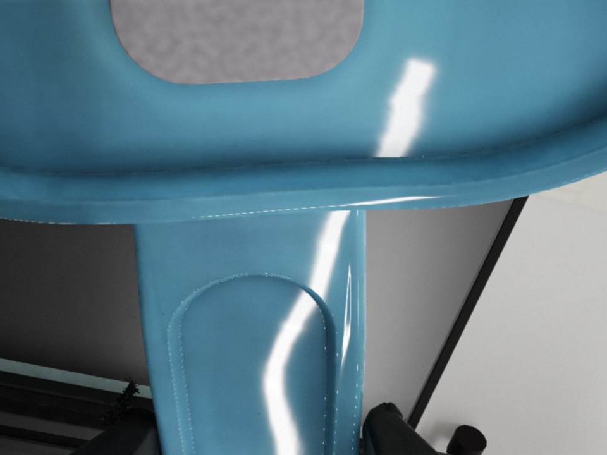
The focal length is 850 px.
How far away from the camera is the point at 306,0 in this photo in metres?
0.079

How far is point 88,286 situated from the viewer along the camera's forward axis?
29.1 cm

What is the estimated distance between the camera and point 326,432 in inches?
4.30

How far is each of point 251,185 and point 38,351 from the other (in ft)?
0.796

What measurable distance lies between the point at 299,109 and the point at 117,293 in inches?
8.64

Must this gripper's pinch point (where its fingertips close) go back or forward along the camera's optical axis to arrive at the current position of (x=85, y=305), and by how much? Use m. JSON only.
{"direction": "forward", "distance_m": 0.181}

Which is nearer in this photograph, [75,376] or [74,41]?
[74,41]

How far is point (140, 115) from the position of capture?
0.283 feet

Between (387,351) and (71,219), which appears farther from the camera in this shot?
(387,351)

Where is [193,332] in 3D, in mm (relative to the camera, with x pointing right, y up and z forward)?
(-13, -12, 99)

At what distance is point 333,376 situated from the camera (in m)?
0.102

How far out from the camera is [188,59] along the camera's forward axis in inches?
3.25

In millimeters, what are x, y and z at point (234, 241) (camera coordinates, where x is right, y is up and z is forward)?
(-7, -2, 90)

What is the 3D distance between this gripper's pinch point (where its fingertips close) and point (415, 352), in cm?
19.9

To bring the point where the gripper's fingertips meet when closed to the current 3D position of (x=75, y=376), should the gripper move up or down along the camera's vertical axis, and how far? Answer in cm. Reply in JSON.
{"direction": "down", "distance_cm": 3.0}

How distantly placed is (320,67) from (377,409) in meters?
0.048

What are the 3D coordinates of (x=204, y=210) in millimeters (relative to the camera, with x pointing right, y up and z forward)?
(-10, 2, 88)

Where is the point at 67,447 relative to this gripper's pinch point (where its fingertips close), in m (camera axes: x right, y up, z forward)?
(-0.080, -0.055, 0.193)

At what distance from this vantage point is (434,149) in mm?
88

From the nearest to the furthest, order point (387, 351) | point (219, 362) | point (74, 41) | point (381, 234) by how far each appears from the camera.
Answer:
point (74, 41), point (219, 362), point (381, 234), point (387, 351)

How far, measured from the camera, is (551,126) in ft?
0.283

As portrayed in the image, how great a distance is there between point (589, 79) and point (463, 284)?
0.211 metres

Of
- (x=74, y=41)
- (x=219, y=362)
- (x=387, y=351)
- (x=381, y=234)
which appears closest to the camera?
(x=74, y=41)

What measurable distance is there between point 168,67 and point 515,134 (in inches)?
1.41

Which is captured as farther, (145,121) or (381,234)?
(381,234)

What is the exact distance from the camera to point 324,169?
3.49 inches
